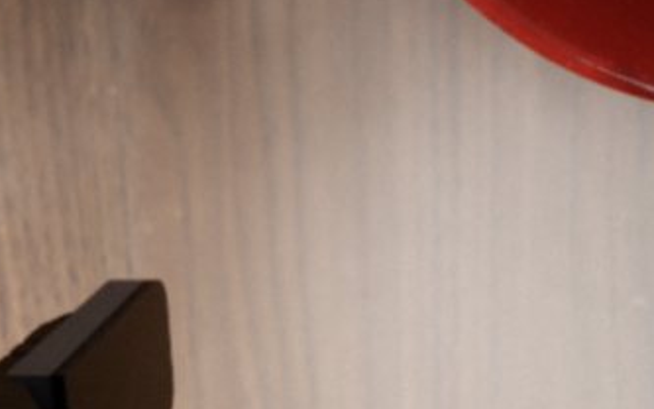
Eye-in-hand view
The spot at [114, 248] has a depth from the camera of 26.2 cm.
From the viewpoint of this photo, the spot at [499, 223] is 24.6 cm away.
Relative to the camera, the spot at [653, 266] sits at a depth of 24.4 cm.
